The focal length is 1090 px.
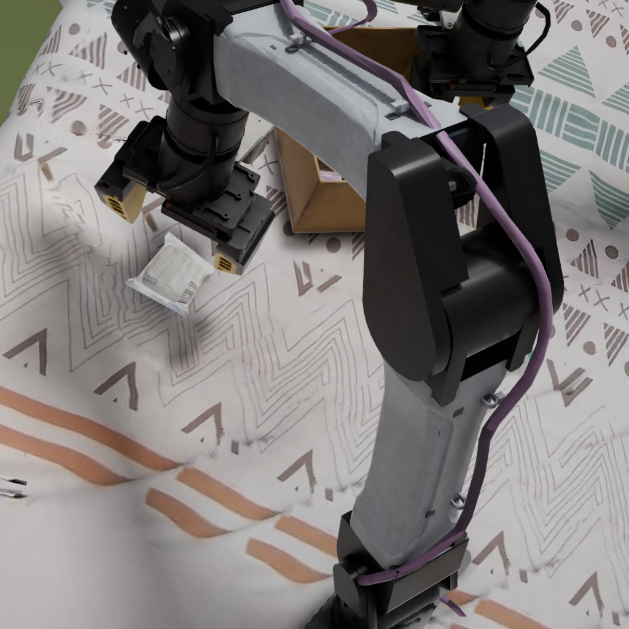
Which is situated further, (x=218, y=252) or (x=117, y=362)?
(x=117, y=362)

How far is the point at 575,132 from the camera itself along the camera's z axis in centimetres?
119.9

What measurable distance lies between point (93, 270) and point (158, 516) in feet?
0.763

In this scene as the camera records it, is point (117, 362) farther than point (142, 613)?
Yes

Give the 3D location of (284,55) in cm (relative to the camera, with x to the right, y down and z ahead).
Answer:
(-1.7, -15.0, 62.9)

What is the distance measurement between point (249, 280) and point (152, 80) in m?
0.271

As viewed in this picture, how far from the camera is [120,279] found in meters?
0.970

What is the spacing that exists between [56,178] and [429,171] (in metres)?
0.551

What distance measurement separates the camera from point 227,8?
2.194 feet

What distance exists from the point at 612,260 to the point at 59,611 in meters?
0.640

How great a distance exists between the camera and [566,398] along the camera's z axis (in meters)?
1.025

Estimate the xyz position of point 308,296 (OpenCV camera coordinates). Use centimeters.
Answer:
(-0.6, -1.6, 101.8)

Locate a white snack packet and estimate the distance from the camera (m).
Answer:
(172, 269), 0.969 m

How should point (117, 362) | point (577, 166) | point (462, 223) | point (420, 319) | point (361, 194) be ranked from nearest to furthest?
point (420, 319) < point (361, 194) < point (117, 362) < point (462, 223) < point (577, 166)

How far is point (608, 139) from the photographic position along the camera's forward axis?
1207mm

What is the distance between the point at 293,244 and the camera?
104.6 centimetres

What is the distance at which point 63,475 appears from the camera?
2.791 ft

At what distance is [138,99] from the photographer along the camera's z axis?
1081 mm
